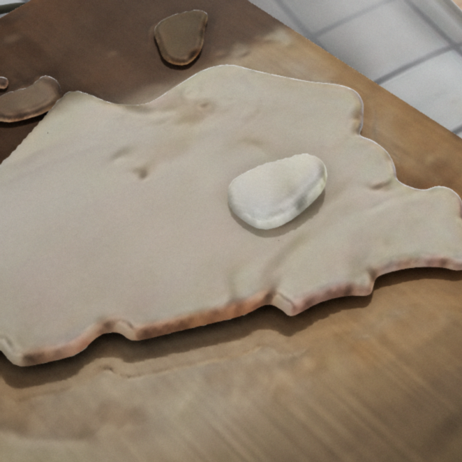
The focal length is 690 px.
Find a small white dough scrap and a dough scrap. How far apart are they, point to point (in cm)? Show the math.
Small white dough scrap: pixel (279, 202), depth ≈ 21.9 cm
Dough scrap: pixel (183, 43), depth ≈ 27.0 cm
Difference across the image ≈ 7.7 cm
Depth difference = 27.0 − 21.9 = 5.1 cm
Distance = √(difference across the image² + depth difference²) = √(7.7² + 5.1²) = 9.2 cm
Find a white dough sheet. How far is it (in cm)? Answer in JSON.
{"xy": [134, 259], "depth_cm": 21.5}
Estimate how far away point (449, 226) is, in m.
0.22
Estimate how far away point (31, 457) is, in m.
0.19
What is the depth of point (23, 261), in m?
0.22
